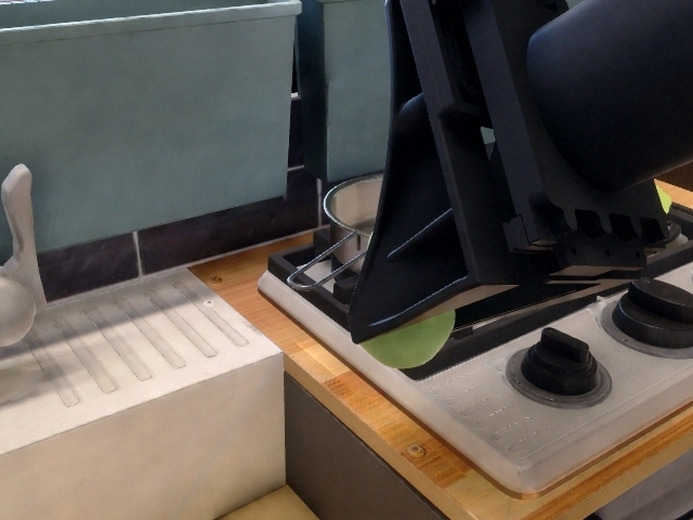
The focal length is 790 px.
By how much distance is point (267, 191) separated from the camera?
47.4 cm

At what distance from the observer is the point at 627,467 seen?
0.339 m

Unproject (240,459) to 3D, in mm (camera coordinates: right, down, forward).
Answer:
(-57, 108, 426)

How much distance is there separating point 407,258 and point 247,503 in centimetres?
23.3

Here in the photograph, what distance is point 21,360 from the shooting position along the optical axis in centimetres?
40.1

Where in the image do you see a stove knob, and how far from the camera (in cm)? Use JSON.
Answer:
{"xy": [650, 299], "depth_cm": 40.7}

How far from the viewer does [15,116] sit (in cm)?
36.4

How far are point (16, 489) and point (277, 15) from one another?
0.869 ft

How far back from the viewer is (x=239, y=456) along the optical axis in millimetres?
424

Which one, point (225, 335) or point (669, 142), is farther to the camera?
point (225, 335)

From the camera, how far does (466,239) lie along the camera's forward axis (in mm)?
228

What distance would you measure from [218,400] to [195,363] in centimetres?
2.2

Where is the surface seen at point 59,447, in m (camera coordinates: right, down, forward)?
(-0.129, 0.085, 0.354)

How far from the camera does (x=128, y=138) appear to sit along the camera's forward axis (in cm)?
40.3

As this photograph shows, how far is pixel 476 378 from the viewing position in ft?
1.228

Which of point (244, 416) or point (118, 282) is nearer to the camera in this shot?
point (244, 416)

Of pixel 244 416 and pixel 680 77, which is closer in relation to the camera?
pixel 680 77
